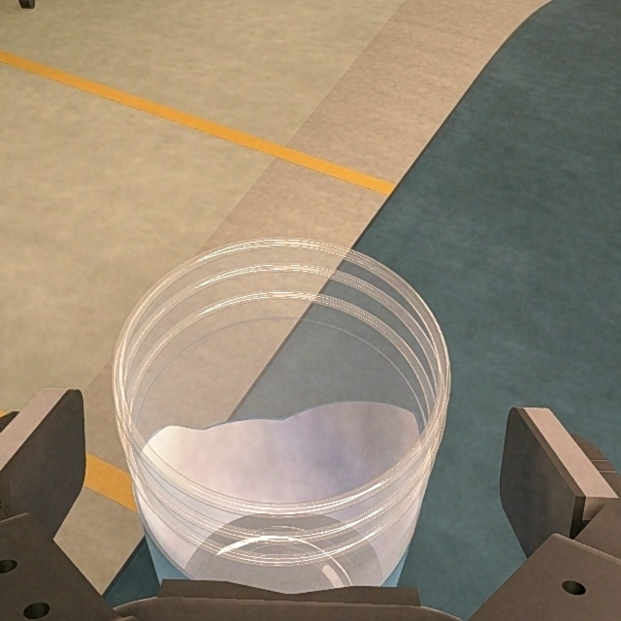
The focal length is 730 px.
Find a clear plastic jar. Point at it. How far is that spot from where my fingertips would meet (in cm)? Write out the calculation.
Where the fingertips would meet: at (295, 429), depth: about 15.4 cm
Clear plastic jar: at (232, 438), depth: about 17.5 cm
Ahead = object depth - fingertip depth = 17.5 - 15.4 = 2.1 cm
Right of the fingertips: about -1.5 cm
Down from the fingertips: about 0.5 cm
Straight-line distance = sqrt(ahead^2 + right^2 + down^2) = sqrt(2.1^2 + (-1.5)^2 + 0.5^2) = 2.6 cm
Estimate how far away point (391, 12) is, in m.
1.880
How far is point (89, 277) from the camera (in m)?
1.270
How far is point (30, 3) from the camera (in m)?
1.799
